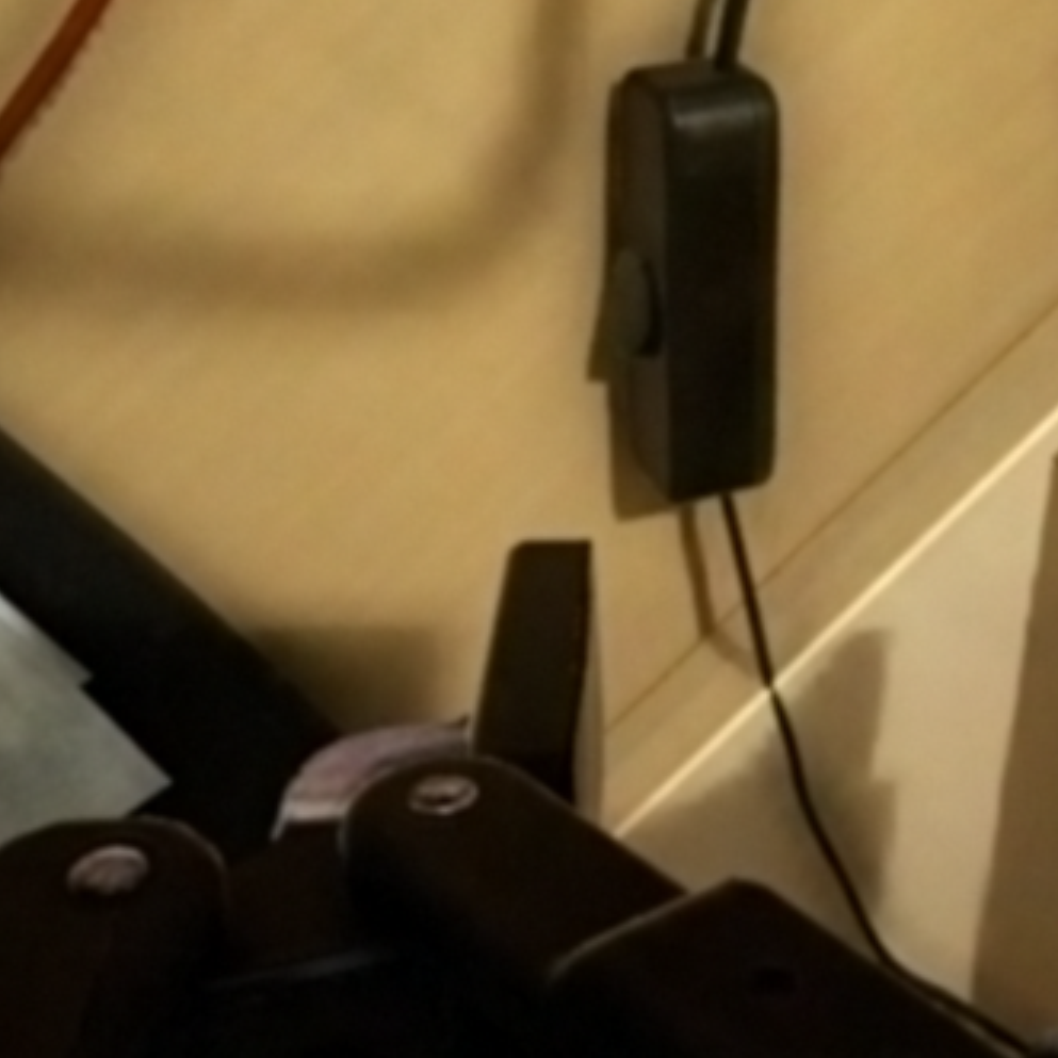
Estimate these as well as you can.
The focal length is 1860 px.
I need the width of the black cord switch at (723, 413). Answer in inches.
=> Approximately 0.9 inches.
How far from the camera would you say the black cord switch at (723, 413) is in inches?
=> Approximately 9.7 inches.
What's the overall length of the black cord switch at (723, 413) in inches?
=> Approximately 2.3 inches.
